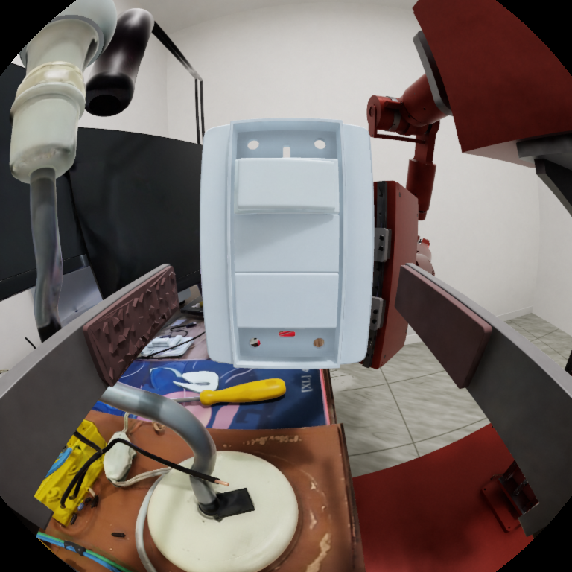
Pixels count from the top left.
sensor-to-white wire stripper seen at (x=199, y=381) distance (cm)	30.8
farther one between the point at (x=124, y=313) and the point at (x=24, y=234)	point at (x=24, y=234)
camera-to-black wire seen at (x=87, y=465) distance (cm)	9.6
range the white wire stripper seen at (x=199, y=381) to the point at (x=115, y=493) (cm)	19.7
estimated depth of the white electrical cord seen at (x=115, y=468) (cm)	13.3
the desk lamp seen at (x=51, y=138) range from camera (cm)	5.0
